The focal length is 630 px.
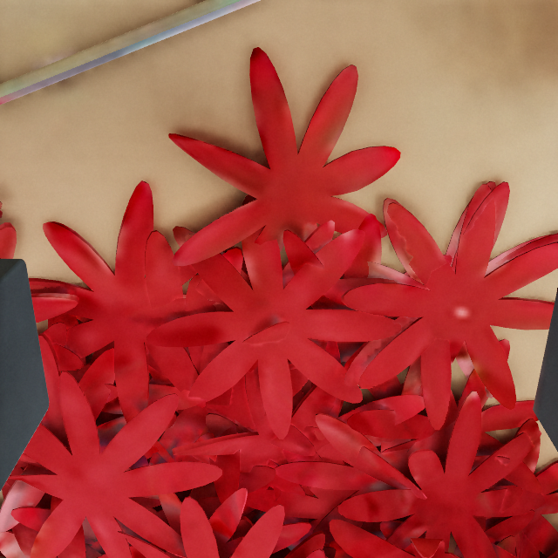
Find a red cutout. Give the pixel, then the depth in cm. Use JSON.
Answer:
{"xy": [297, 189], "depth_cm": 15.2}

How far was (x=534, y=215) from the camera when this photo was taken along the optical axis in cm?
15.6

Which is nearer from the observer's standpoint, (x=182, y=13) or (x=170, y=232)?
(x=182, y=13)

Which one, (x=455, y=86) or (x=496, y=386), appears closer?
(x=455, y=86)

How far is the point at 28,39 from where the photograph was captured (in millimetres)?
139

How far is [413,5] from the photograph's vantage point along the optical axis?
0.136 m

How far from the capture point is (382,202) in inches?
6.08

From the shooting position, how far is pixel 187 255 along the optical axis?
15.0 cm

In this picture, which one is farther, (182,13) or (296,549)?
(296,549)

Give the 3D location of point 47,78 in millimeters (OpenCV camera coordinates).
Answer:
(-51, -44, 139)

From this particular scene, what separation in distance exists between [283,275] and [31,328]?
0.088 metres

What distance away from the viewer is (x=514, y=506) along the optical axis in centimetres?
18.5

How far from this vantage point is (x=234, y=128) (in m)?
0.147

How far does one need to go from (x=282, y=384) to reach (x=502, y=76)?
0.091m

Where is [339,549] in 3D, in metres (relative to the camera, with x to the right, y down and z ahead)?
(0.019, 0.083, 0.194)

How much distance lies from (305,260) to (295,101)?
3.8 centimetres

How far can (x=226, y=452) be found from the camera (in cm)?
17.3

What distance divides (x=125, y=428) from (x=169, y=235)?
0.051m
